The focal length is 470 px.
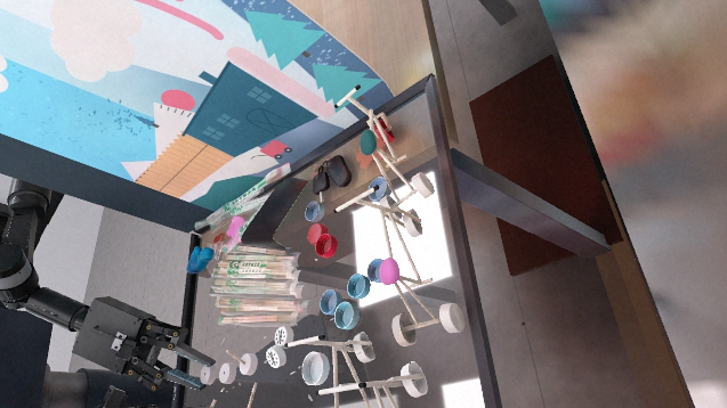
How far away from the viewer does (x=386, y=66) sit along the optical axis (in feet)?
2.34

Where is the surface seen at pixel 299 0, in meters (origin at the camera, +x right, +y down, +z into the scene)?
(-0.133, -0.423, 0.986)

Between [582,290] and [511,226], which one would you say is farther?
[511,226]

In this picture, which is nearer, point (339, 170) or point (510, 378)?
point (339, 170)

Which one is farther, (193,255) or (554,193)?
(554,193)

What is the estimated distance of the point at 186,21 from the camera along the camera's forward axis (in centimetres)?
54.3

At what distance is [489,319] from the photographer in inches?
52.13

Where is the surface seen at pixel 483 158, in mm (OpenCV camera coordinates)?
(375, -141, 1486)

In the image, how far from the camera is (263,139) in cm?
73.8

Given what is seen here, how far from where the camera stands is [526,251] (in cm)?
129.0

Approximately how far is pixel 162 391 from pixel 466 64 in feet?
4.53

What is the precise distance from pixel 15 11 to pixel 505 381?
4.063 ft

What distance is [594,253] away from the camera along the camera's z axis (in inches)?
45.67

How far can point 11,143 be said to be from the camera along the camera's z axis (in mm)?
716

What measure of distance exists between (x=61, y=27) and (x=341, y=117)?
0.36 meters

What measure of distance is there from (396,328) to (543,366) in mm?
843

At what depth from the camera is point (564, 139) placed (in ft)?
4.32

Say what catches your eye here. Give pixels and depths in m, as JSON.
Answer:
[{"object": "black curved sheet", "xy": [272, 217], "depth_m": 0.727}, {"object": "wrapped chopsticks", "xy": [239, 310], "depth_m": 0.758}, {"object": "blue cap", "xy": [358, 287], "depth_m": 0.598}]
